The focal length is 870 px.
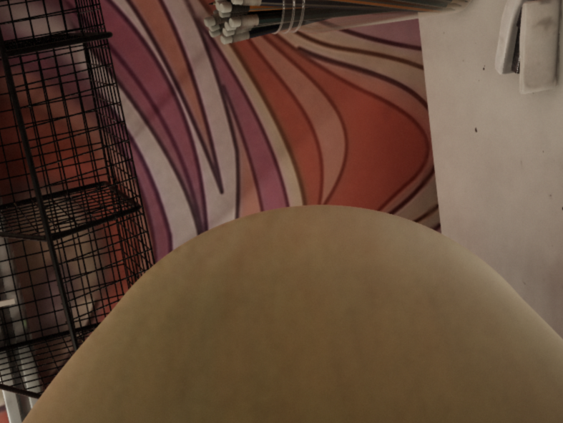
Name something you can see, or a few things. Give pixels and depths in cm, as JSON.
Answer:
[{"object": "wire basket", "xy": [30, 47], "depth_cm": 52.5}]

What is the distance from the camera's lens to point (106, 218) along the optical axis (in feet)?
1.891

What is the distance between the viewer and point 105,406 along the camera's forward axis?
0.071 meters

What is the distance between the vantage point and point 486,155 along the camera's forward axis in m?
0.646

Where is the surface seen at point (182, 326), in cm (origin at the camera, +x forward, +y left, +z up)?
(8.1, 0.9, -1.1)

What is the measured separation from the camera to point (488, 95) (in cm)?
62.7

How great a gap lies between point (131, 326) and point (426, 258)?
36mm

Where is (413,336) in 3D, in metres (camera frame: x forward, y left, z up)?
(0.074, -0.011, -0.011)

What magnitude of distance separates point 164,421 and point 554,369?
0.037 meters

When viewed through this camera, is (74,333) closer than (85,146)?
Yes

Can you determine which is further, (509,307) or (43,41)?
(43,41)

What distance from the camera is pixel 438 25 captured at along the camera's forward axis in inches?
26.72

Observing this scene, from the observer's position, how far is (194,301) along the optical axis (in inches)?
3.46

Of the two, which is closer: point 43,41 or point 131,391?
point 131,391

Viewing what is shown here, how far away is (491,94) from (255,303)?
569mm

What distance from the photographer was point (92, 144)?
0.690m

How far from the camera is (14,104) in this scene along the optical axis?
522 mm
